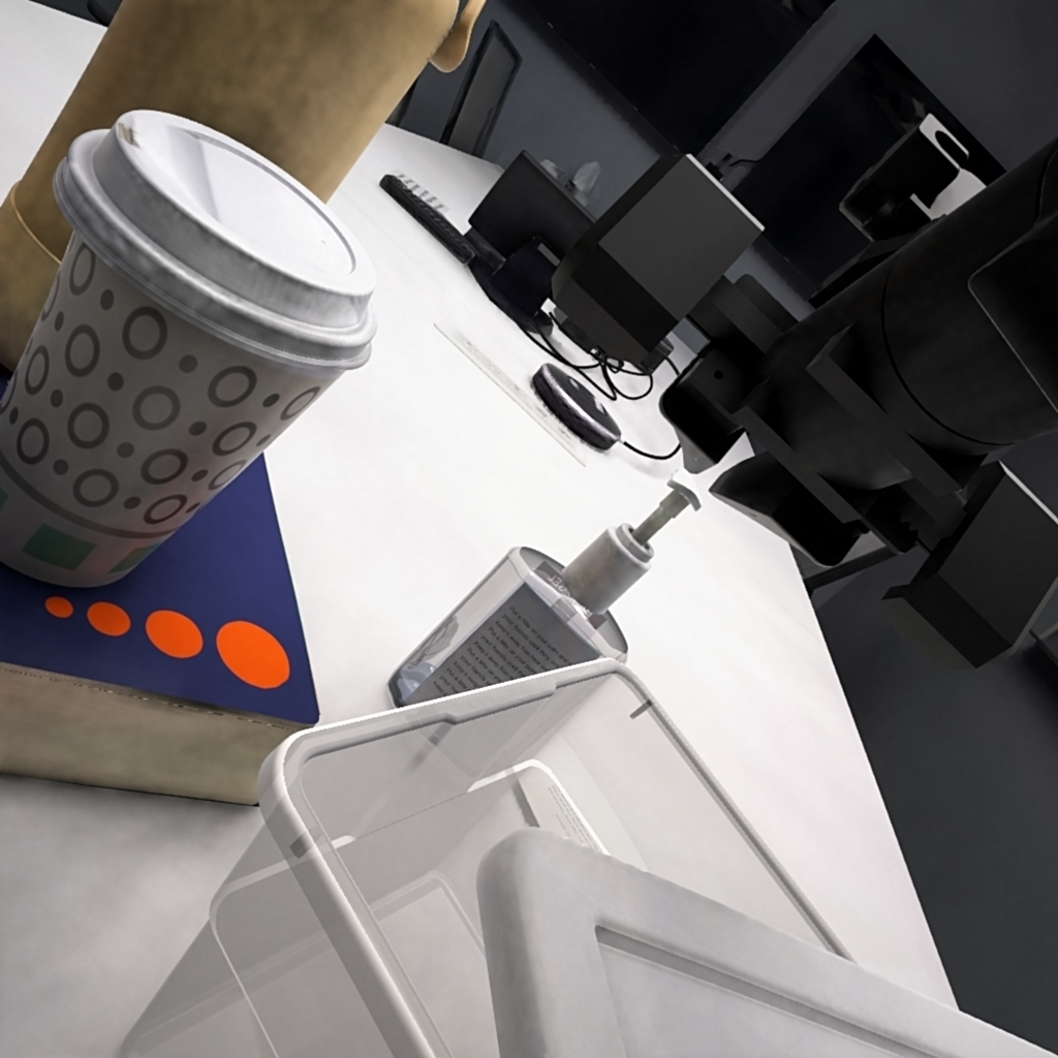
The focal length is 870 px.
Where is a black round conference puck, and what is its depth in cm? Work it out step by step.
Position in the image: (589, 421)
Endpoints: (538, 369), (613, 444)
Apparent size = √((613 − 538)² + (444 − 369)²) = 106 px
Actual size ≈ 13.4 cm
Distance from the camera = focal length × actual size ÷ apparent size = 870 × 13.4 ÷ 106 = 110.0 cm
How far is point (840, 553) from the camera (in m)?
0.293
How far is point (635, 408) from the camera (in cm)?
153.3
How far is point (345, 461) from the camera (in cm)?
57.6
